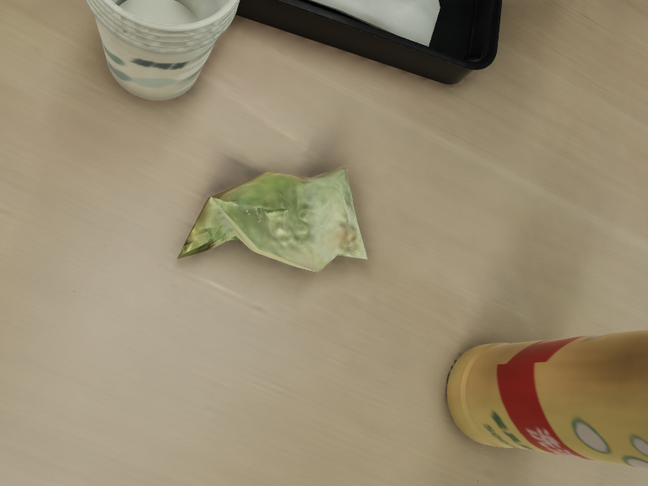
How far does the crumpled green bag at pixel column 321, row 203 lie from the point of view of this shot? ~35.4 cm
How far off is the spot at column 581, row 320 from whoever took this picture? ~43.7 cm
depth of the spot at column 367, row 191 ~41.0 cm
